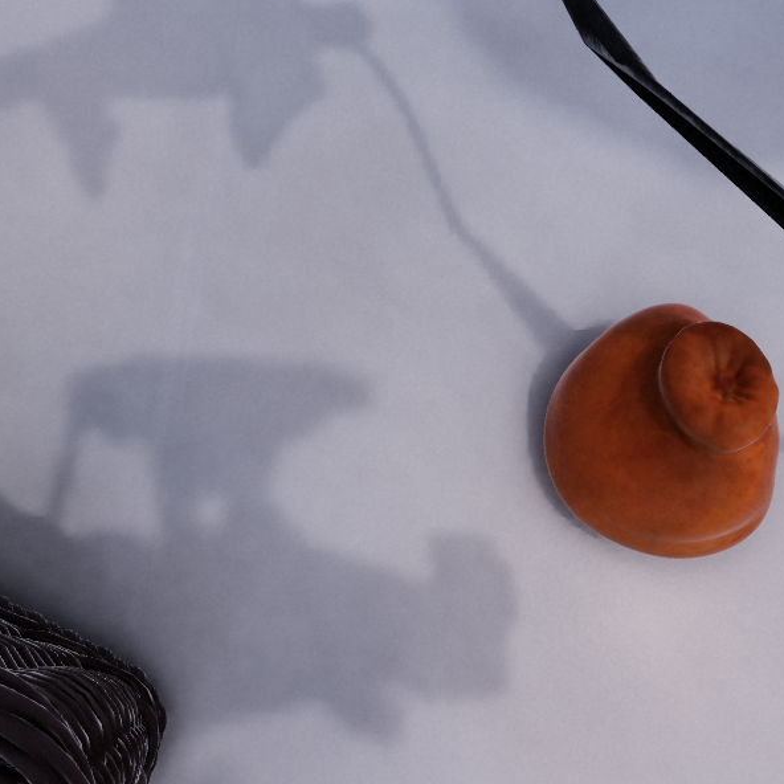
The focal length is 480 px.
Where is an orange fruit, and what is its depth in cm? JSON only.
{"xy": [650, 439], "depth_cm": 15.3}
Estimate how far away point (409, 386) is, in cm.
20.7
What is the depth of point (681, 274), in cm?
21.5
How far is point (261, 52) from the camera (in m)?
0.237
